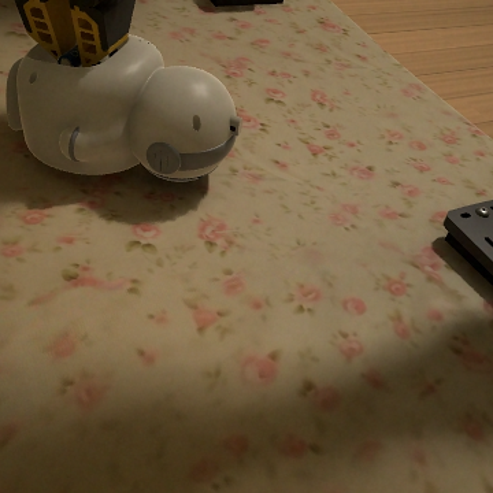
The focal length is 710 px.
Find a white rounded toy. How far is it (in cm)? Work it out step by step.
Location: (141, 102)
Edge pixels: (5, 96), (236, 114)
Span in pixels = sqrt((236 - 5)^2 + (114 - 96)^2) = 232 px
Physical span: about 18.0 cm
Distance = focal length * physical span / span in pixels = 710 * 18.0 / 232 = 55.1 cm
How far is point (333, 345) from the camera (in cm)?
48.2
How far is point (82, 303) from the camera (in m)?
0.463
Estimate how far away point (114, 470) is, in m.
0.380
